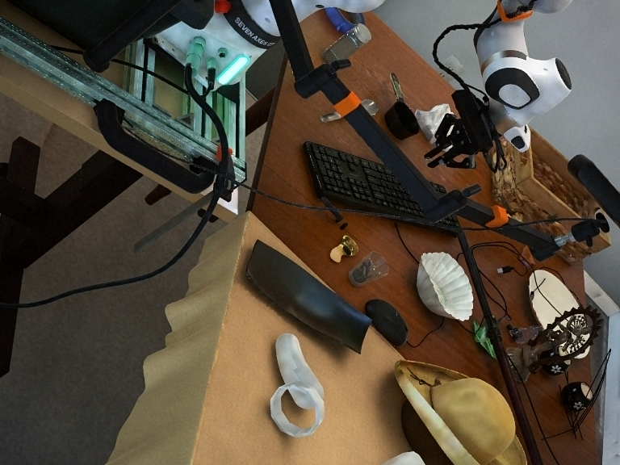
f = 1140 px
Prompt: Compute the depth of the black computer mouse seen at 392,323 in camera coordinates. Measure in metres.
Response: Depth: 2.11 m.

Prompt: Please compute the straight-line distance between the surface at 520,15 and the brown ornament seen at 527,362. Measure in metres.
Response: About 0.71 m apart.

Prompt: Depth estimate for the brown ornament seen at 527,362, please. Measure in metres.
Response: About 2.37 m.

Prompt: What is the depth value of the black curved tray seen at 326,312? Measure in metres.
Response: Somewhere near 2.00 m.

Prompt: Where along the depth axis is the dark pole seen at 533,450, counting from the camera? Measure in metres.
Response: Roughly 2.24 m.

